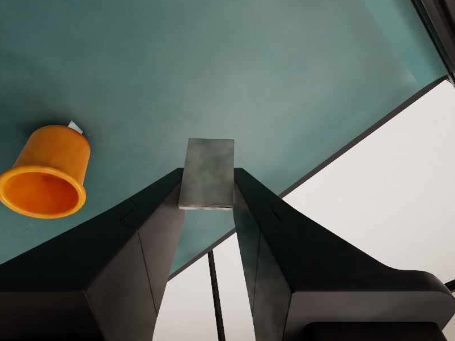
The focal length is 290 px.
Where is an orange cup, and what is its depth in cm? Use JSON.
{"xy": [51, 157], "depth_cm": 21.6}
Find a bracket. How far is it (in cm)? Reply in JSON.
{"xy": [218, 160], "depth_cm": 10.9}
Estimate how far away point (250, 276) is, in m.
0.08
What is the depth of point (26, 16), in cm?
19.4
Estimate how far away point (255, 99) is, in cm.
26.9
